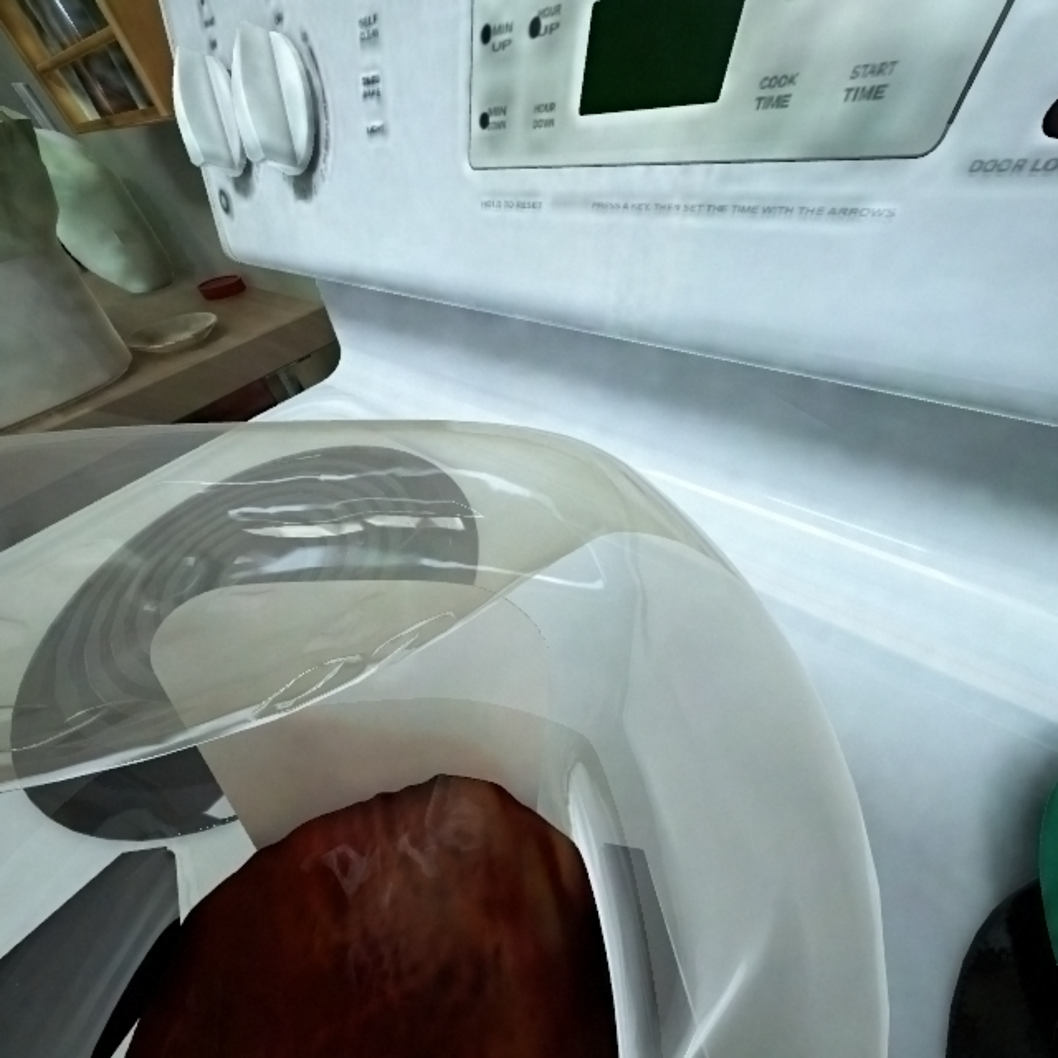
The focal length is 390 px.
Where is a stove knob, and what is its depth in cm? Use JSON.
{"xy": [273, 108], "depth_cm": 18.7}
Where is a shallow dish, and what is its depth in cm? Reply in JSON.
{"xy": [154, 336], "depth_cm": 50.3}
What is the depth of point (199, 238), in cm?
64.5
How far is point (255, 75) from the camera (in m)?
0.180
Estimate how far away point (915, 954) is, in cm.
11.4
